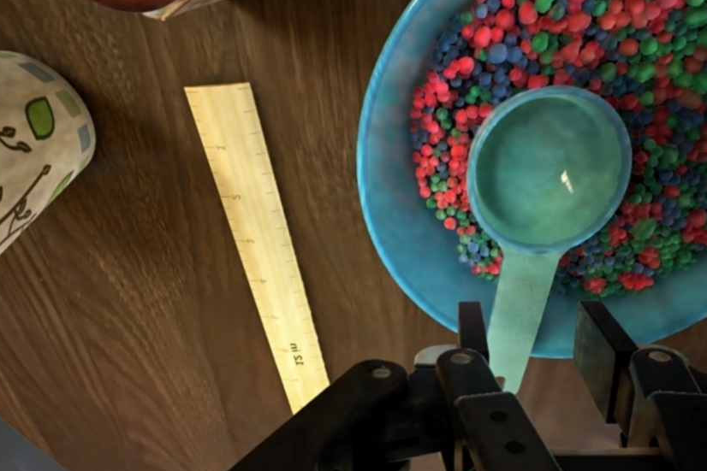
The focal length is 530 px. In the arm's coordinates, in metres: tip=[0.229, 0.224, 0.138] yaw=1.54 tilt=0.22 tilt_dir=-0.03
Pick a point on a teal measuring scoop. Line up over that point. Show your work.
Teal measuring scoop: at (565, 191)
Spot straight below the gripper: (508, 252)
Offset right in the image ≈ 0.027 m
Offset up in the image ≈ 0.013 m
Image right, in the arm's axes = (cos(yaw), sin(yaw)) = (cos(1.54), sin(1.54)) = (0.031, 1.000)
Image up, in the arm's axes = (-sin(yaw), cos(yaw)) = (-1.000, 0.031)
Move = offset right × image right + offset up × image up = 0.027 × (0.031, 1.000) + 0.013 × (-1.000, 0.031) = (-0.012, 0.027) m
Target = tip + move = (0.229, 0.224) + (-0.012, 0.027) = (0.217, 0.251) m
Distance to move = √((-0.012)² + 0.027²) = 0.030 m
Lined up already (within 0.02 m)? 0.030 ≥ 0.02, so no
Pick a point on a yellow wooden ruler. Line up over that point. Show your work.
Yellow wooden ruler: at (269, 246)
Spot straight below the gripper: (508, 252)
Offset right in the image ≈ -0.118 m
Offset up in the image ≈ -0.033 m
Image right, in the arm's axes = (cos(yaw), sin(yaw)) = (cos(1.54), sin(1.54)) = (0.031, 1.000)
Image up, in the arm's axes = (-sin(yaw), cos(yaw)) = (-1.000, 0.031)
Move = offset right × image right + offset up × image up = -0.118 × (0.031, 1.000) + (-0.033) × (-1.000, 0.031) = (0.029, -0.119) m
Target = tip + move = (0.229, 0.224) + (0.029, -0.119) = (0.258, 0.105) m
Distance to move = √(0.029² + (-0.119)²) = 0.122 m
Lined up already (within 0.02 m)? 0.122 ≥ 0.02, so no
